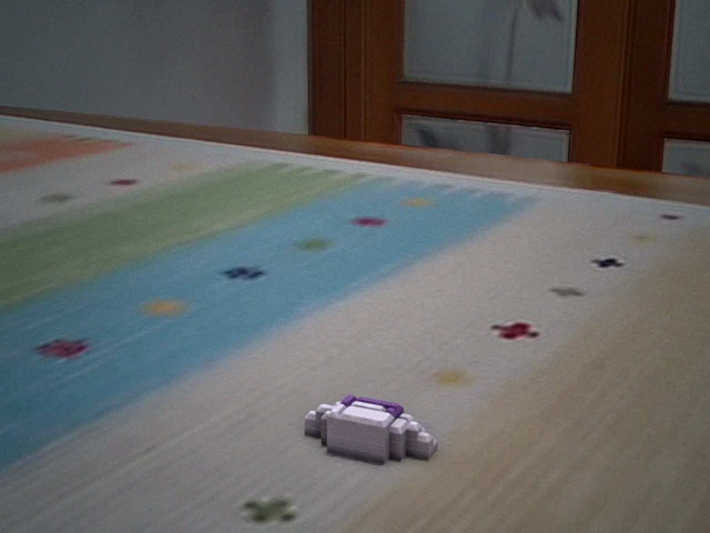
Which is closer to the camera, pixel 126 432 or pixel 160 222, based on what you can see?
pixel 126 432

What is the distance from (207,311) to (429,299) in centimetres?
10.1

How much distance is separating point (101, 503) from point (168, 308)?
0.172 m

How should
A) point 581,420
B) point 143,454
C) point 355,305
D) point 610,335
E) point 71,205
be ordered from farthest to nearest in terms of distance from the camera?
point 71,205 > point 355,305 > point 610,335 > point 581,420 > point 143,454

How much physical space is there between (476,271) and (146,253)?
0.172 meters

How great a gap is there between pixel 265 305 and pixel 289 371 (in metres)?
0.078

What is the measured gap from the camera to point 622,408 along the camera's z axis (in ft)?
1.251

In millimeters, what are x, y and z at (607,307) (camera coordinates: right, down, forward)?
(113, 19, 484)

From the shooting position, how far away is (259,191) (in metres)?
0.700

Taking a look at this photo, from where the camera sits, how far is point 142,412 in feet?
1.236

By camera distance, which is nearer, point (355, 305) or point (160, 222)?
point (355, 305)

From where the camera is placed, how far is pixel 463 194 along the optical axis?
69.4 cm

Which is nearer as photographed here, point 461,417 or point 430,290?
point 461,417

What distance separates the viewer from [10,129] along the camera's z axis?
0.918 m

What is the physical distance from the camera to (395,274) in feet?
1.739

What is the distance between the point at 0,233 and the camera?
0.600m

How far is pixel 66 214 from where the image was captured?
0.642 meters

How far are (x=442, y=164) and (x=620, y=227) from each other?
7.82 inches

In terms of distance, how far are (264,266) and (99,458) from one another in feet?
0.694

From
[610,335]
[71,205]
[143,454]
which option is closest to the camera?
[143,454]

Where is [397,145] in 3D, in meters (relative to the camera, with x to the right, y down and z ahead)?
(0.034, -0.096, 0.855)

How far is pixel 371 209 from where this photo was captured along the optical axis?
0.654m

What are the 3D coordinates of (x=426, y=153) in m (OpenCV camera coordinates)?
(0.055, -0.087, 0.825)
